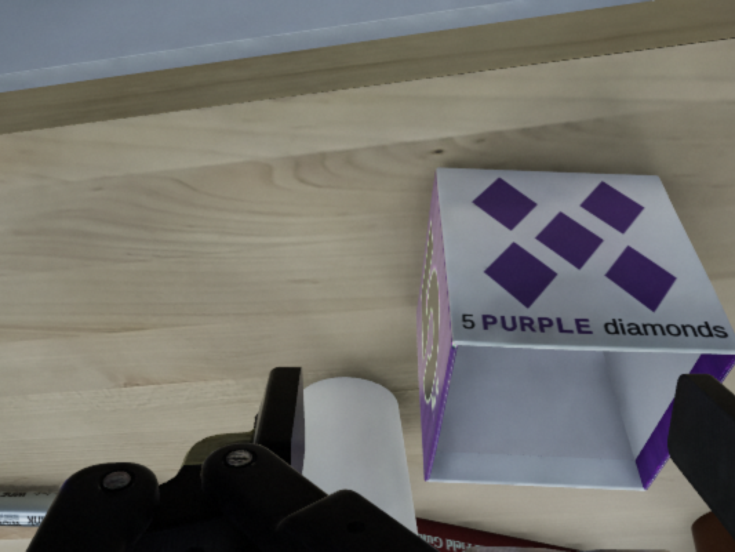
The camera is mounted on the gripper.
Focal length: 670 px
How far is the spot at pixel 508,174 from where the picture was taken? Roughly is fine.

Approximately 24 centimeters.

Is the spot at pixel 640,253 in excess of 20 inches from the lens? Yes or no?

no

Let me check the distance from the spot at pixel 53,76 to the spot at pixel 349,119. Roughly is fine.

~14 centimeters

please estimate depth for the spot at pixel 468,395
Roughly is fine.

Roughly 26 centimeters from the viewpoint.

